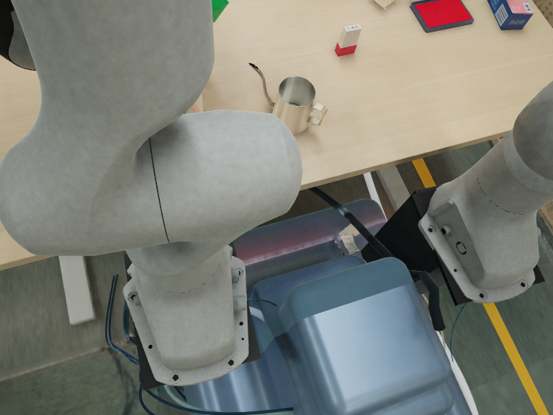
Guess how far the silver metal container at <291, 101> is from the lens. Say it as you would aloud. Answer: eight hundred fifty-five millimetres
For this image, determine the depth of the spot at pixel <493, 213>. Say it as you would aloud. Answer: six hundred sixty-seven millimetres
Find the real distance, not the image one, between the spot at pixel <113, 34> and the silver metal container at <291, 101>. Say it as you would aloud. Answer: six hundred fifty millimetres
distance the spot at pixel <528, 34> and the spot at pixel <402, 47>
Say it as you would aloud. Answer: three hundred fifteen millimetres
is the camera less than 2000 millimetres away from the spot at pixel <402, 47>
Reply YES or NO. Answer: YES
